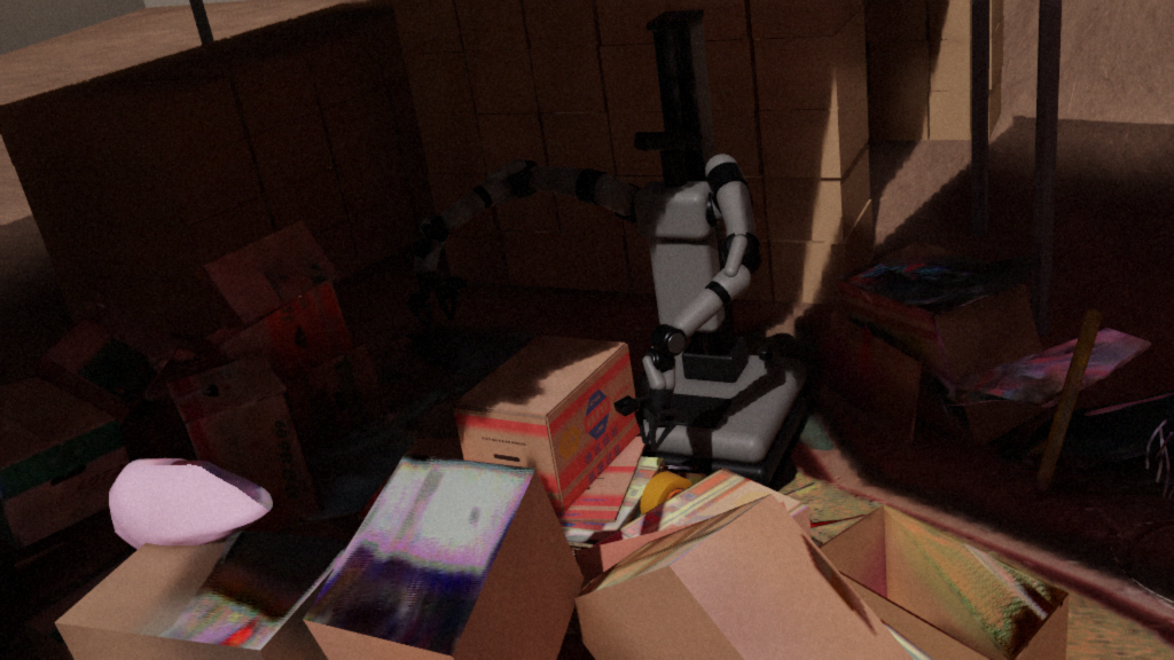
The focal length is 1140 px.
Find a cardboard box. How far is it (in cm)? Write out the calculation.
Location: (245, 284)
Endpoints: (214, 299), (319, 247)
Span in pixels = √((319 − 214)² + (299 − 247)²) = 117 px
True span ≈ 37.4 cm
Depth = focal length × true span / span in pixels = 1140 × 37.4 / 117 = 364.4 cm
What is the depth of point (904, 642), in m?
2.149
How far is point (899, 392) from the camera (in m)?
3.174
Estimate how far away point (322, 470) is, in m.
3.521
